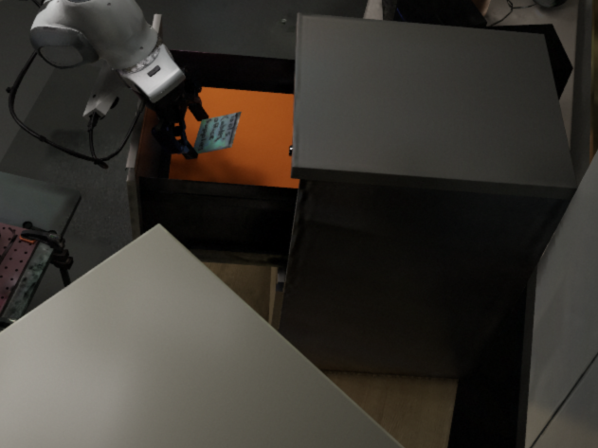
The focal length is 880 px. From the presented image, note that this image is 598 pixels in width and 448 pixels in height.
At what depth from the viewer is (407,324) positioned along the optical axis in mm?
1789

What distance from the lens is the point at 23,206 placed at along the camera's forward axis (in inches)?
84.19

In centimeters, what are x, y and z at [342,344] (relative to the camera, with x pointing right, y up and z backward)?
(9.2, -25.3, -185.9)

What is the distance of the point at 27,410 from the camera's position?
1.026 metres

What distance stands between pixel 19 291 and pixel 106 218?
4.168 ft

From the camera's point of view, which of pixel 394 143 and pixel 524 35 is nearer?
pixel 394 143

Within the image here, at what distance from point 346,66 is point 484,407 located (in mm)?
1707

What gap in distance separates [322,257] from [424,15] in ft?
2.753

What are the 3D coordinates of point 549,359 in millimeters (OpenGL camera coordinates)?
(385, -209, -1360)

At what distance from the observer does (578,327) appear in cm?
123.6

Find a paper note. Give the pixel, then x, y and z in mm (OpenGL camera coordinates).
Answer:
[222, 134], at (-128, 148, -1472)

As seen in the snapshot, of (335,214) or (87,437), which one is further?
(335,214)

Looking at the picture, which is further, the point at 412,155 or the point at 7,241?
the point at 7,241

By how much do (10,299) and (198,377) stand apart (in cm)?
104.7

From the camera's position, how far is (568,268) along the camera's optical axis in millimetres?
1372

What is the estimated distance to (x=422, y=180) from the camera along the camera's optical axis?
1429 mm

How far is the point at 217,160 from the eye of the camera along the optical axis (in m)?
1.617

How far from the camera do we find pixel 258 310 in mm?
2036
